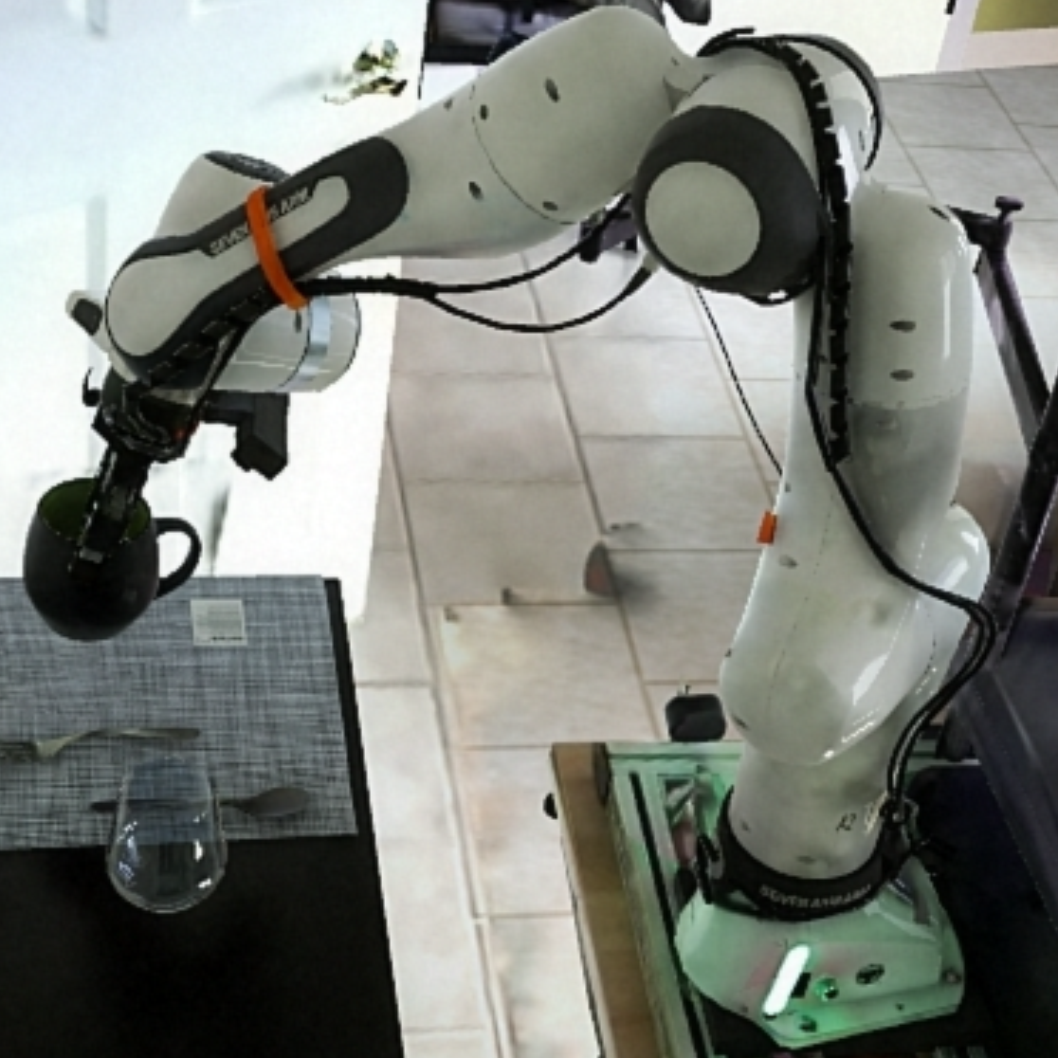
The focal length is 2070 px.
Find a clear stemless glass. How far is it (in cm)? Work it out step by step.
Location: (180, 857)
Edges: (166, 757), (166, 912)
Apparent span = 912 − 757 = 155 px
Actual span ≈ 11.6 cm
Depth = focal length × actual span / apparent span = 2070 × 11.6 / 155 = 154.9 cm
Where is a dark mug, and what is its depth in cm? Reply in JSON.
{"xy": [58, 598], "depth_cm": 161.2}
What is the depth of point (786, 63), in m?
1.202
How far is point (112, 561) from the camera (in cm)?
159.9
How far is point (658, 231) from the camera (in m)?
1.169
